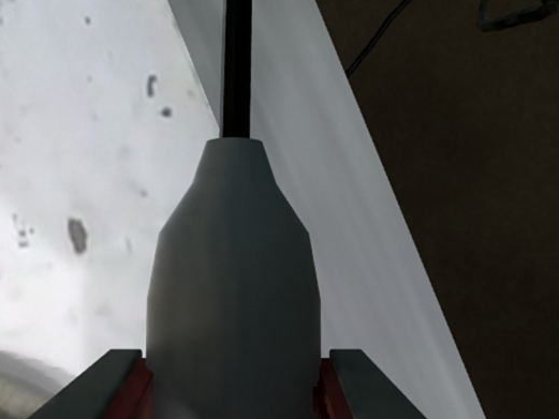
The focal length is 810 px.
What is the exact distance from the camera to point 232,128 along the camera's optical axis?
0.11 m

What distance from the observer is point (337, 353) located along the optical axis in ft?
0.37

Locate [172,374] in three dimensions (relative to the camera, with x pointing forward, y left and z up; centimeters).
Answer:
(10.3, 1.3, -2.1)

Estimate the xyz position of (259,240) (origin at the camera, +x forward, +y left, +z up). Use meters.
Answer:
(0.104, 0.003, -0.004)

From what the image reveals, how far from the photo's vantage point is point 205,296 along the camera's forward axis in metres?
0.10

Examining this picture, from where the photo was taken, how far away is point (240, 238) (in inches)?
4.06

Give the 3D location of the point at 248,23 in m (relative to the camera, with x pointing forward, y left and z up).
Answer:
(0.118, 0.005, 0.027)

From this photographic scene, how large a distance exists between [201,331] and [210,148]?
0.03 m

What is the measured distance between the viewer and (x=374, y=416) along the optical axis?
0.277ft

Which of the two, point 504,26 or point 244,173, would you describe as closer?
point 244,173

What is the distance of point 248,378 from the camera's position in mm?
100

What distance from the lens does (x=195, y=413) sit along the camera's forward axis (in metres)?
0.10

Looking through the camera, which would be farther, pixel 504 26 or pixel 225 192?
pixel 504 26

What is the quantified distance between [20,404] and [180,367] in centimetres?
9.4

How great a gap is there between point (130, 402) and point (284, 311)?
2.3cm

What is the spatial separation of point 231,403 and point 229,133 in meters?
0.04

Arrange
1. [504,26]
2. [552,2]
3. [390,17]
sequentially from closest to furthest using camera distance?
[552,2] < [504,26] < [390,17]

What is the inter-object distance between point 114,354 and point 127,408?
0.02 metres

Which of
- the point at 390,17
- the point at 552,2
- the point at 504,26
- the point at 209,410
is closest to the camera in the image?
the point at 209,410

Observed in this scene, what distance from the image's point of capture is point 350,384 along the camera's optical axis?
0.10 metres

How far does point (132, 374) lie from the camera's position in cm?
10.5

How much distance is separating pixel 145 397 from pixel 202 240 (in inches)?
0.80

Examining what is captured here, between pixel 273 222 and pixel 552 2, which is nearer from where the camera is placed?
pixel 273 222
